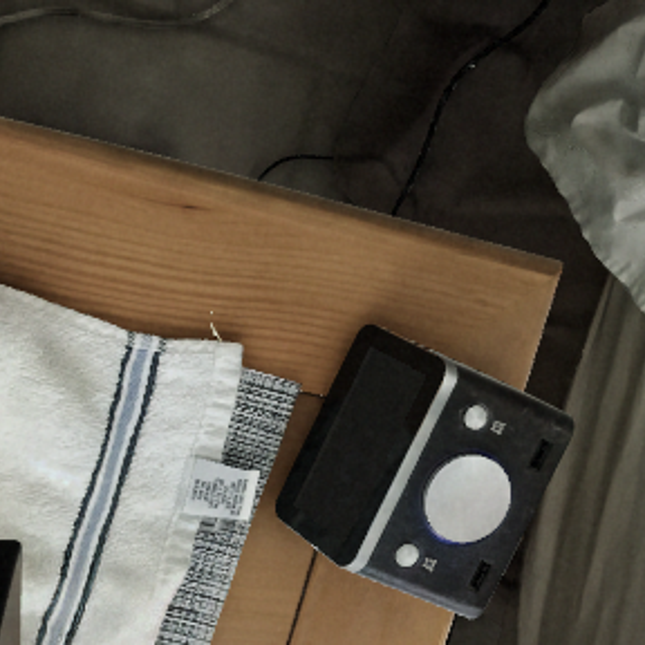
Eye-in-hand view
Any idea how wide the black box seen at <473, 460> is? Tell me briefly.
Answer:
For the black box seen at <473, 460>, the width is 10.1 centimetres.
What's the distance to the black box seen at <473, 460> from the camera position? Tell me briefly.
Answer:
Looking through the camera, the black box seen at <473, 460> is about 54.5 centimetres away.
